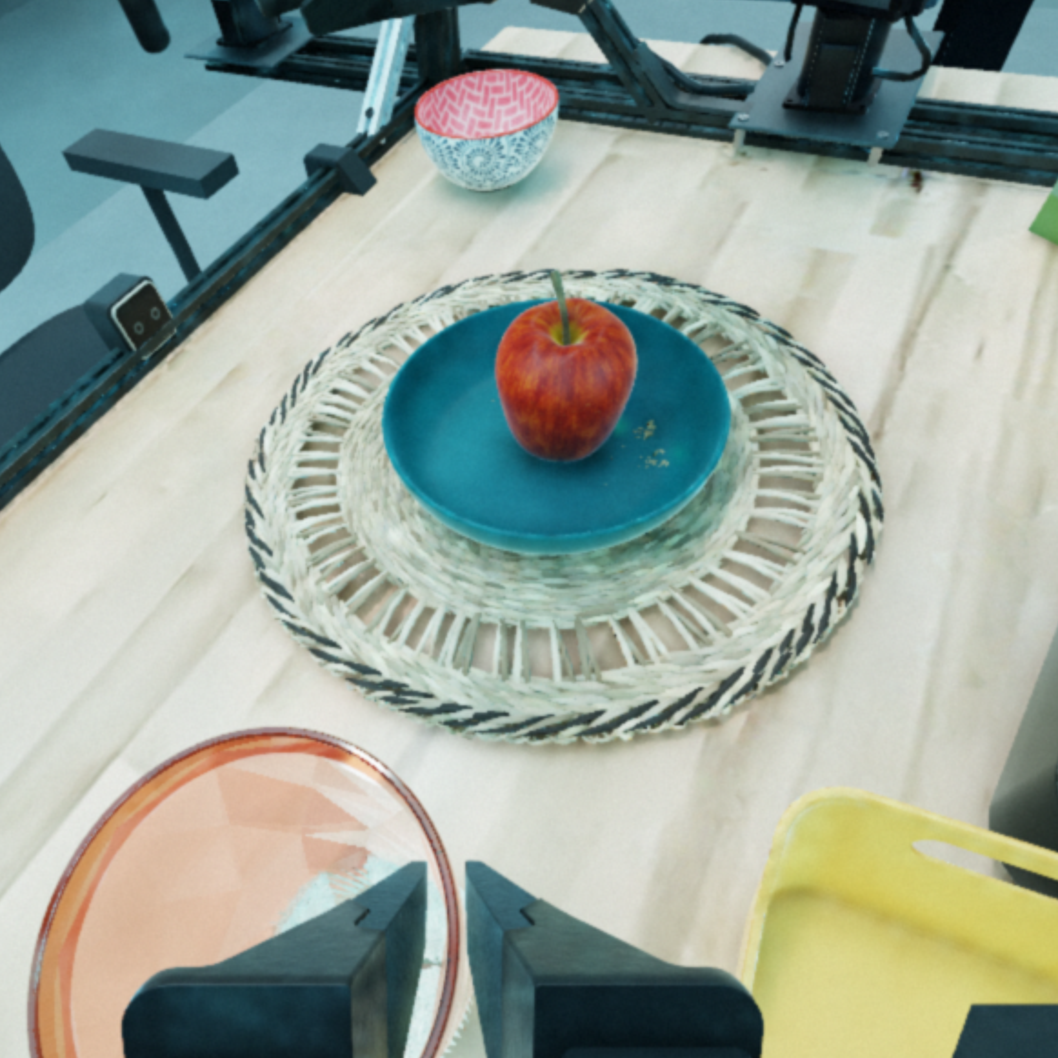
- the red apple est. width: 7.6 cm
- estimated depth of the red apple: 34.8 cm
